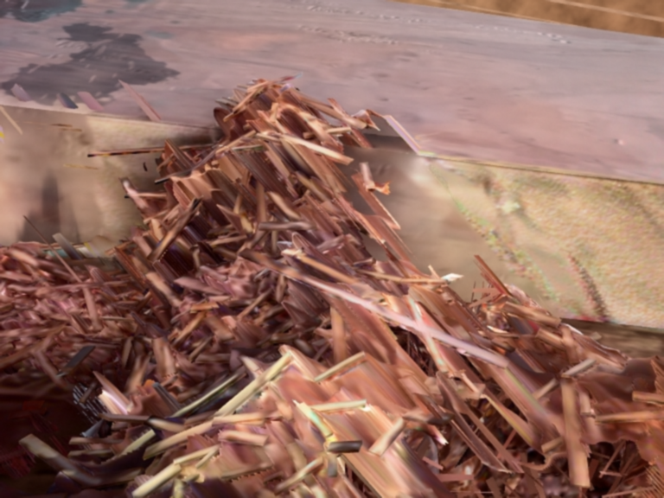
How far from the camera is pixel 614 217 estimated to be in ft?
1.113

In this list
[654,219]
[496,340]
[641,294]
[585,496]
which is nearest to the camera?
[585,496]

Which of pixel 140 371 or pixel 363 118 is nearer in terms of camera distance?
pixel 140 371

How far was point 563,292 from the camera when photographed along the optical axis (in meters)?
0.367

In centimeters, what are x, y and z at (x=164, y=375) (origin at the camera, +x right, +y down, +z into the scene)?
(-5.0, 3.8, 24.4)

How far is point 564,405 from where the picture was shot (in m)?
0.238

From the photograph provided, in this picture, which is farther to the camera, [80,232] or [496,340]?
[80,232]

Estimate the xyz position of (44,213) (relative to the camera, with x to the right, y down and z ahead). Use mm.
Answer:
(-121, -15, 345)

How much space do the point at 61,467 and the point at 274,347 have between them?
73 mm

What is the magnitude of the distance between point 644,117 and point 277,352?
0.236m

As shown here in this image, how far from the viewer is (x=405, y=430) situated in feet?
0.717

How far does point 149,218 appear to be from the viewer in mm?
314

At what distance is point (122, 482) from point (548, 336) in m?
0.147

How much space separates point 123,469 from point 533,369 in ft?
0.414

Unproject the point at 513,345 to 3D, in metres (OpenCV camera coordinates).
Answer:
(0.060, 0.032, 0.271)

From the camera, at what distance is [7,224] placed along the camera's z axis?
0.350m

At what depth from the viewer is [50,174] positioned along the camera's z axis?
33.1cm

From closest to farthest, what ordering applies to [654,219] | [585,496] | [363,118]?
[585,496]
[363,118]
[654,219]

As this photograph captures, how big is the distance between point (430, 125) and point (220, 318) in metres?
0.134

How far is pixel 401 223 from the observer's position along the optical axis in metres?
0.343

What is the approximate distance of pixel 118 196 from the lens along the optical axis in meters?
0.338

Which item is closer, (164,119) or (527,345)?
(527,345)

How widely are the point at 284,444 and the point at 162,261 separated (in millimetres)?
107
